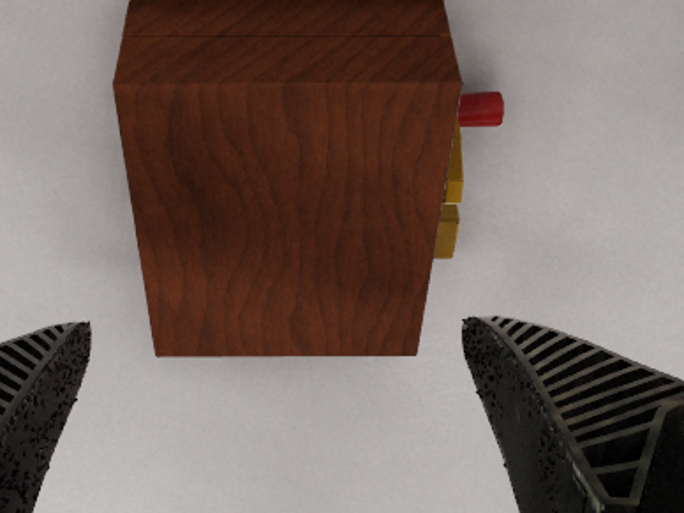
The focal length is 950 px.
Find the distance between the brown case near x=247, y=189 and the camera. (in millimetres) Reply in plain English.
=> The camera is 185 millimeters from the brown case near x=247, y=189.
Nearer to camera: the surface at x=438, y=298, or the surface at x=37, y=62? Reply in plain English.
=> The surface at x=37, y=62 is closest.
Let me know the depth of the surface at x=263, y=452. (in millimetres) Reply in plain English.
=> The depth is 309 millimeters.
